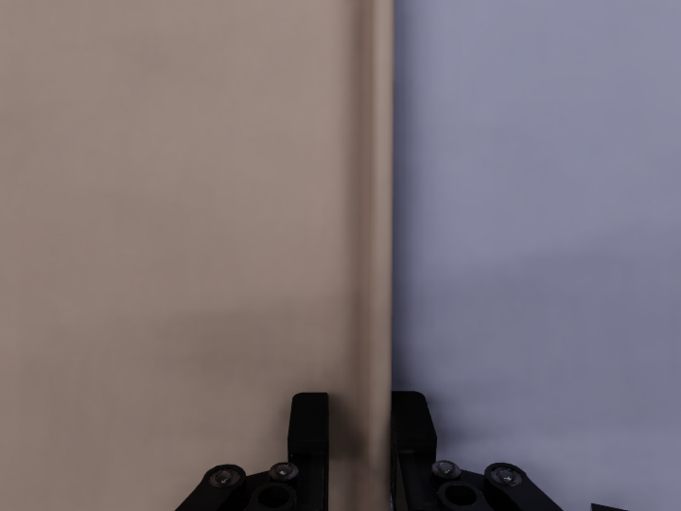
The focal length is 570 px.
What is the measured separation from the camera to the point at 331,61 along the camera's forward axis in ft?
0.432

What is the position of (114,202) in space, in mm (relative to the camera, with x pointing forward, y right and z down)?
(135, -54, -13)

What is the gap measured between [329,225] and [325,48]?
4.1cm

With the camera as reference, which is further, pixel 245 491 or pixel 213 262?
pixel 213 262

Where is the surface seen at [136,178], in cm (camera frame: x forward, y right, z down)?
(13.5, -4.8, -1.8)

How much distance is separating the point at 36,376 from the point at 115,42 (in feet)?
0.270

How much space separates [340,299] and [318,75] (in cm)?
5.2

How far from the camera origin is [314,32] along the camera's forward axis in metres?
0.132

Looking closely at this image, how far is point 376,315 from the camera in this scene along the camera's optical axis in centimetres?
11.9

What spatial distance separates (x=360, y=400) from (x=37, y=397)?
78 mm

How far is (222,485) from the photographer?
97 millimetres

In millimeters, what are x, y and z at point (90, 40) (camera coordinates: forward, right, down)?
(135, -60, -51)

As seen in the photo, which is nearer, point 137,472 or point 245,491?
point 245,491

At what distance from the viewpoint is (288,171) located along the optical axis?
13.2 centimetres

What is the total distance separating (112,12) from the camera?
135 millimetres

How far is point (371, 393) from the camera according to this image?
12.0 centimetres

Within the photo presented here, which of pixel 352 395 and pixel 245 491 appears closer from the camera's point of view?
pixel 245 491

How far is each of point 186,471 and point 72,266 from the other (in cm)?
5.6

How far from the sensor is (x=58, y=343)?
0.446 feet

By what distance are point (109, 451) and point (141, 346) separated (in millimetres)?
26

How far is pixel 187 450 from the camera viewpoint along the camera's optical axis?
5.27 inches
